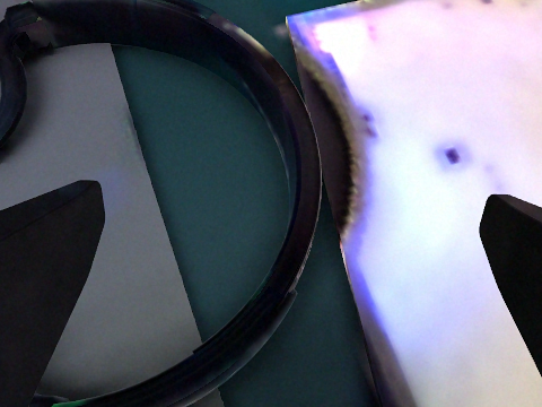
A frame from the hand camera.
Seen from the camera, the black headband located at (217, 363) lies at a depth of 14.6 centimeters.
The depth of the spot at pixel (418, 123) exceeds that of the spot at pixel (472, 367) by 4.3 centimeters.
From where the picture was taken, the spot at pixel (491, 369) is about 16.8 centimeters away.
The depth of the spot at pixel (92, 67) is 22.5 centimeters.
